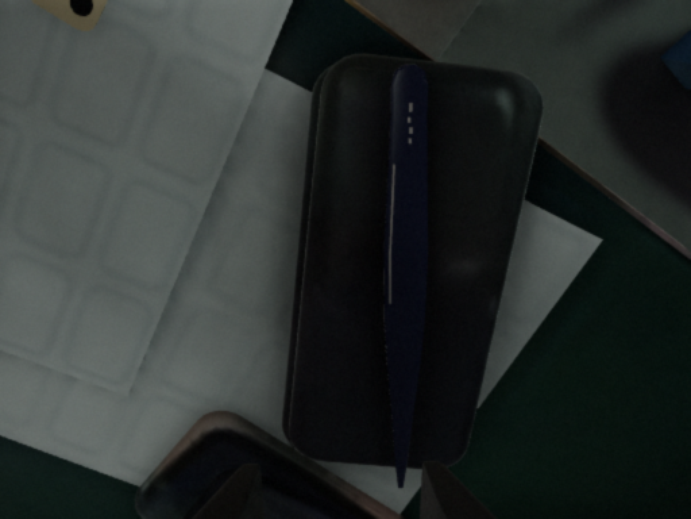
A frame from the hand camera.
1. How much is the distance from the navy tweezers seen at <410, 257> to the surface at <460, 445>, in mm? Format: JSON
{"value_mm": 66}
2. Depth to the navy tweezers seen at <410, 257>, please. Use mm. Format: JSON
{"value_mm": 173}
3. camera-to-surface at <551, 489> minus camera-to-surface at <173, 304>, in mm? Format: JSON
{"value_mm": 33}
